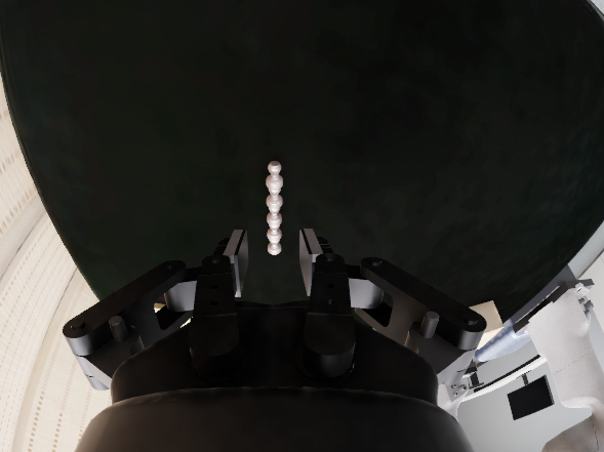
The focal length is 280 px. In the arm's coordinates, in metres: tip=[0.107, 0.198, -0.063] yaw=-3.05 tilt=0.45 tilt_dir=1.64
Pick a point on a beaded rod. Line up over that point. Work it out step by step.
Beaded rod: at (272, 180)
Spot straight below the gripper: (273, 207)
Gap right in the image ≈ 0.000 m
Gap up in the image ≈ 0.019 m
Image right, in the arm's axes = (cos(yaw), sin(yaw)) = (cos(-3.05), sin(-3.05)) = (-0.996, -0.091)
Image up, in the arm's axes = (-sin(yaw), cos(yaw)) = (0.091, -0.996)
Move = gap right × image right + gap up × image up = 0.000 × (-0.996, -0.091) + 0.019 × (0.091, -0.996) = (0.002, -0.019) m
New position = tip + move = (0.107, 0.198) + (0.002, -0.019) = (0.109, 0.179) m
Length of the move = √(0.002² + (-0.019)²) = 0.019 m
Already lined up (within 0.02 m)? 0.019 < 0.02, so yes
